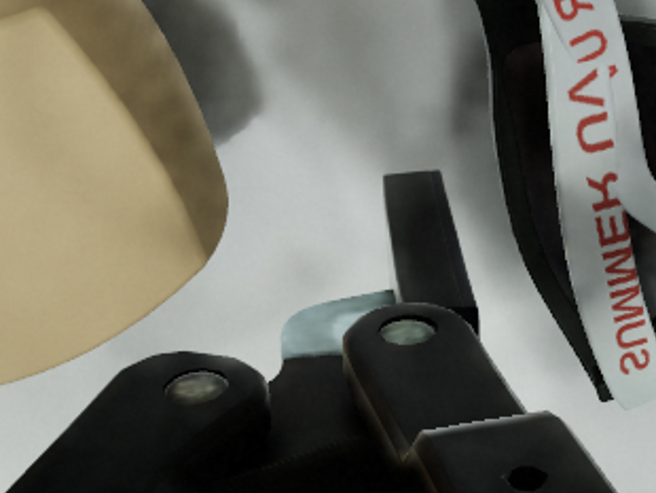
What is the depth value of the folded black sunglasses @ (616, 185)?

About 22.9 cm

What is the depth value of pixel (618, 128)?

About 22.6 cm

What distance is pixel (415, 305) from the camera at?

About 13.1 cm

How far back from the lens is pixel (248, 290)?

About 26.6 cm

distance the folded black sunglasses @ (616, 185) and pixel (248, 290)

About 7.3 cm

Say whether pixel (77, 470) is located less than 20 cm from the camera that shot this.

Yes

